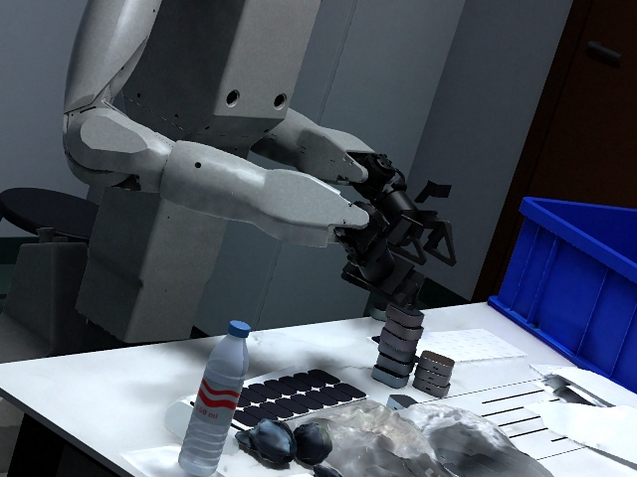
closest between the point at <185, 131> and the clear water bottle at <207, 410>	The clear water bottle at <207, 410>.
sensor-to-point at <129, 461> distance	270 centimetres.
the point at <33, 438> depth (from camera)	285 centimetres.
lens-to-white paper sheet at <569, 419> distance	338 centimetres.
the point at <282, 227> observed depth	308 centimetres.
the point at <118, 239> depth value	354 centimetres.
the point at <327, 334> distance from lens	347 centimetres.
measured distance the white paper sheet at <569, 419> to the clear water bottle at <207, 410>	91 centimetres.
